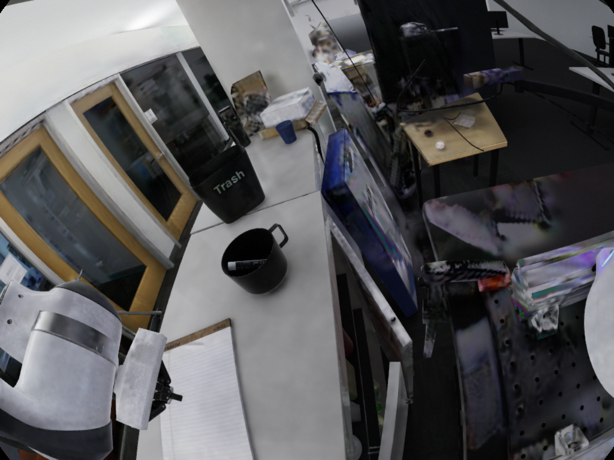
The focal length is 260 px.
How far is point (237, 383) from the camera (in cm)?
39.9
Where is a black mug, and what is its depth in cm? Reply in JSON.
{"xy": [247, 280], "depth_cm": 47.4}
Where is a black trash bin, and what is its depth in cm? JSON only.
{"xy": [223, 176], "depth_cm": 66.4}
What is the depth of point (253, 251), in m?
0.593
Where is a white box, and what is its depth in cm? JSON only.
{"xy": [291, 106], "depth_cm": 102.0}
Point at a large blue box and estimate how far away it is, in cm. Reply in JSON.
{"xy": [349, 187], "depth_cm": 79.3}
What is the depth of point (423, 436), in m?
0.888
